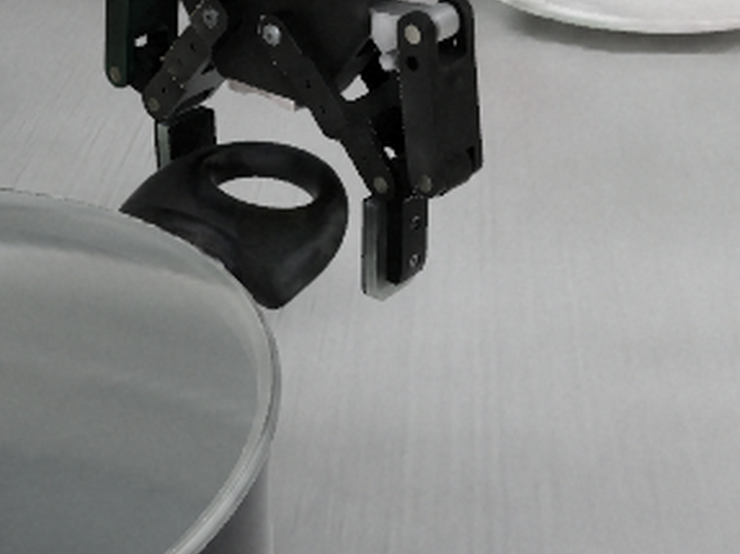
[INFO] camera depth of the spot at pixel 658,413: 592 millimetres
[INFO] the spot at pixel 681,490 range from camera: 551 millimetres
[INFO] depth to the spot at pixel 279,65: 483 millimetres
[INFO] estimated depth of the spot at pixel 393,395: 605 millimetres
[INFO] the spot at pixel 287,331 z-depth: 646 millimetres
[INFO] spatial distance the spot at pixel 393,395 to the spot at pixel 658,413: 103 millimetres
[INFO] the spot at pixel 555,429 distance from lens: 584 millimetres
